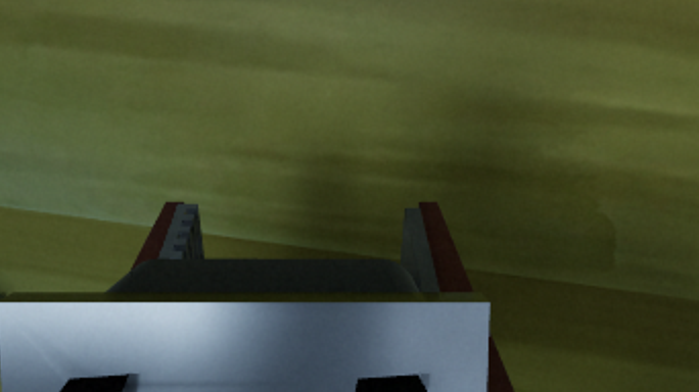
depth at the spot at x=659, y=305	24 cm
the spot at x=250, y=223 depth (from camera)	24 cm
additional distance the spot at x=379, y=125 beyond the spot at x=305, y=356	19 cm
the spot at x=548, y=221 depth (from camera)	23 cm
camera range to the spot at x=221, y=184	24 cm
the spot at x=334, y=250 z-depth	24 cm
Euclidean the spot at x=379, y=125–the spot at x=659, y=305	12 cm
